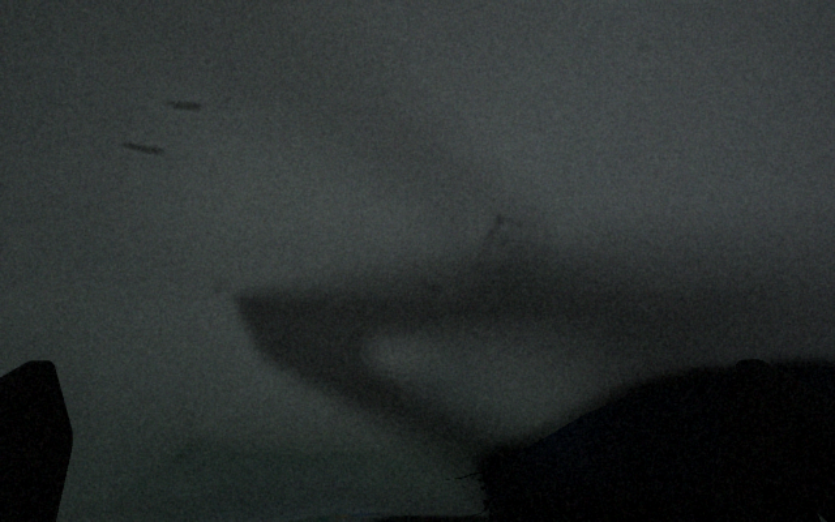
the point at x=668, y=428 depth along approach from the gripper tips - 3 centimetres
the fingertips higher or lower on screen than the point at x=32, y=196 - lower
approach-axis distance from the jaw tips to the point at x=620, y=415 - 3 centimetres
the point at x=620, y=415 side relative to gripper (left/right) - right
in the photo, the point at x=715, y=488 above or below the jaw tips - below
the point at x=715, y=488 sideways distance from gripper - 6 centimetres right
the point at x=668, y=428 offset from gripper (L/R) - 5 centimetres right
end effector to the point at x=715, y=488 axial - 3 centimetres
